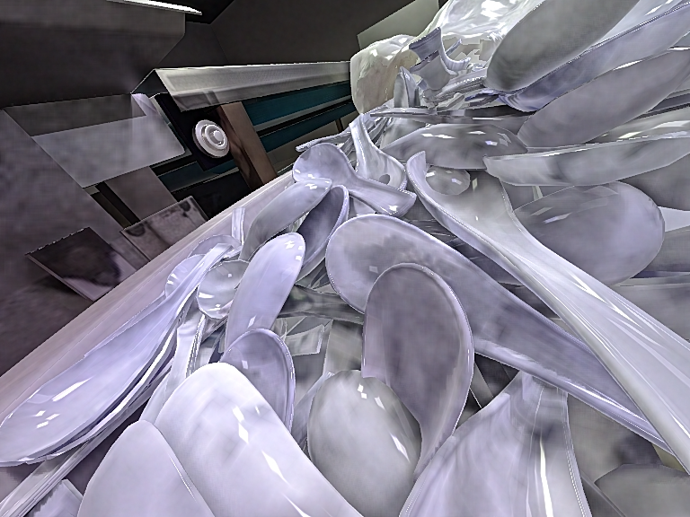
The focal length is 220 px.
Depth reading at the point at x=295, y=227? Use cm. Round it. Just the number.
23
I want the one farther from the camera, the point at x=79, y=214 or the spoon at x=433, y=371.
point at x=79, y=214
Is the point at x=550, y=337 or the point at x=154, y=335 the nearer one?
point at x=550, y=337
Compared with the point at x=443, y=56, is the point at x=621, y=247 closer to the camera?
Yes.
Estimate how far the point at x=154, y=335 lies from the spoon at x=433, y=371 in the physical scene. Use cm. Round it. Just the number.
15
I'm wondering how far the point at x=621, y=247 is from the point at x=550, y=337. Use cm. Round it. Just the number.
4
